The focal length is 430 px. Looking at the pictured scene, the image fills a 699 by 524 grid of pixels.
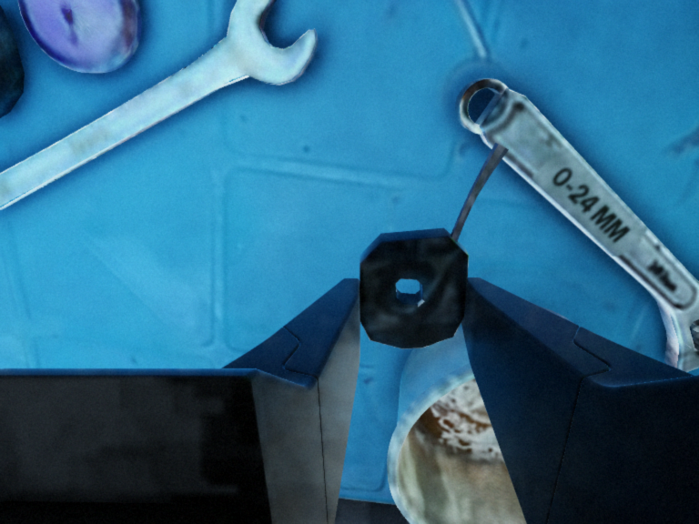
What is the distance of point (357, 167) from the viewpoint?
17.0 centimetres

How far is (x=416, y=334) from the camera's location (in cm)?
10.6

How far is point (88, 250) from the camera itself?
0.619 feet

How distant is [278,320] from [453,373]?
87 mm

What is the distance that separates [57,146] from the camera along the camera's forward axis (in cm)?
16.3

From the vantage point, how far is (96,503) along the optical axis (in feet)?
0.13

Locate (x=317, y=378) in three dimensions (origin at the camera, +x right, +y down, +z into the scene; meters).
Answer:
(-0.004, 0.016, 0.058)

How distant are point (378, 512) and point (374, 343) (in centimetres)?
13.7

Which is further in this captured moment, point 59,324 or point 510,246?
point 59,324

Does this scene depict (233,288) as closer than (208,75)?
No

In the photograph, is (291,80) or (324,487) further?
(291,80)

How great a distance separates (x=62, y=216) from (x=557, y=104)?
20.4cm

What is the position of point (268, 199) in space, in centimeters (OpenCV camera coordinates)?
(-3.4, -2.6, 17.6)

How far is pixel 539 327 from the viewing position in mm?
73

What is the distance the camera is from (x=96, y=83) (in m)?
0.16

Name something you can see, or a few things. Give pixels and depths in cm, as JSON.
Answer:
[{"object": "adjustable wrench", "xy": [548, 158], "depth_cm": 15.5}, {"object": "combination wrench", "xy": [147, 108], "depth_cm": 15.6}]

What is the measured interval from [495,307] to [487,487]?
0.552 feet

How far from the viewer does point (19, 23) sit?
153 mm
